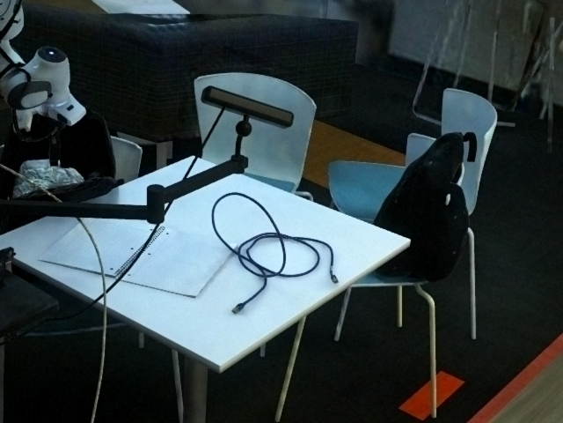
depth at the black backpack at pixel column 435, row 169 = 8.9 feet
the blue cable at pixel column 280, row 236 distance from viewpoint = 7.3 feet
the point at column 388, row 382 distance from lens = 10.5 feet
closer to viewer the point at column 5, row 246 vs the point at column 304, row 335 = The point at column 5, row 246
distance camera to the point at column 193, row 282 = 7.5 feet
